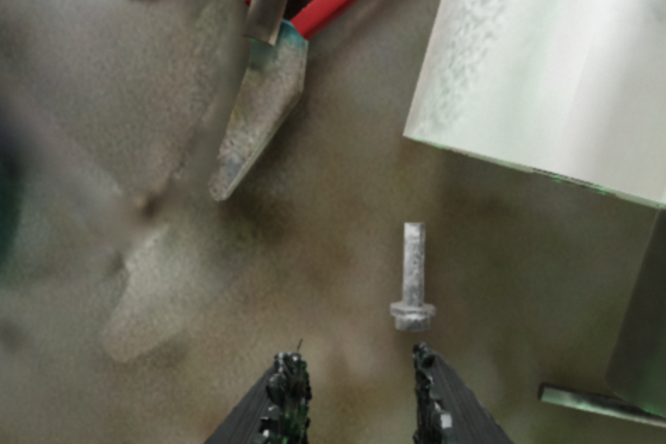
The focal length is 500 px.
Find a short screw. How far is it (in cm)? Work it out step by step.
Pixel: (413, 268)
Endpoints: (412, 223), (412, 331)
Size in pixels = 331 - 223 = 108 px
Actual size ≈ 2.9 cm
Distance from the camera = focal length * actual size / size in pixels = 500 * 2.9 / 108 = 13.4 cm
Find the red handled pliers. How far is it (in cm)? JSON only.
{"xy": [266, 102], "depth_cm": 13.3}
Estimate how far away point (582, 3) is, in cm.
6.1
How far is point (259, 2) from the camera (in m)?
0.124
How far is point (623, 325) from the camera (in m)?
0.106
